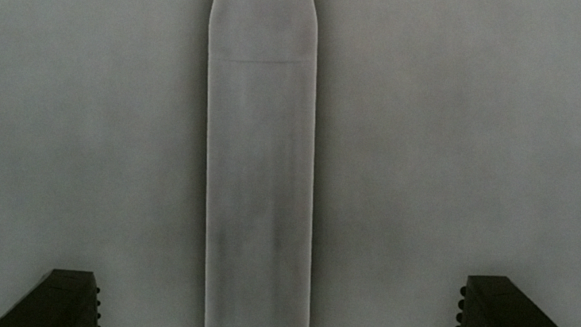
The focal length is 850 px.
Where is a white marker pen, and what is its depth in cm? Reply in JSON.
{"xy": [271, 161], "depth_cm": 12.4}
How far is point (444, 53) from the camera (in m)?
0.14
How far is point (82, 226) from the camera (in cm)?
14.1
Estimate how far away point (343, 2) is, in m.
0.14
